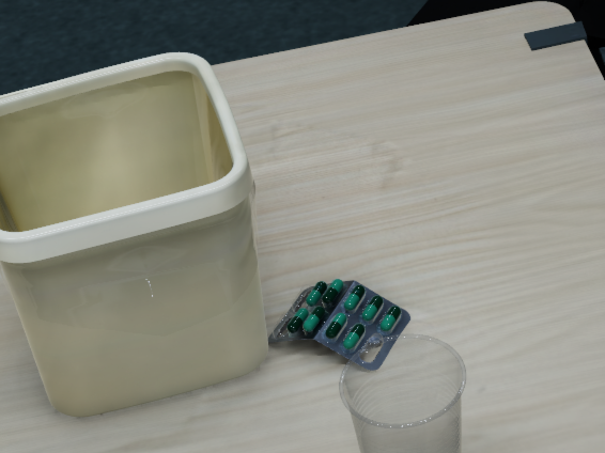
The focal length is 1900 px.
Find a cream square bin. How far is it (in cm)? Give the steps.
Pixel: (96, 354)
Endpoints: (27, 341), (259, 275)
Apparent size = √((259 - 27)² + (341 - 275)²) = 241 px
Actual size ≈ 14.4 cm
Distance from the camera = focal length × actual size / apparent size = 1900 × 14.4 / 241 = 113.5 cm
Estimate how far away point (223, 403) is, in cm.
116.0
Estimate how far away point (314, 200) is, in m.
1.297
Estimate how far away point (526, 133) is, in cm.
132.0
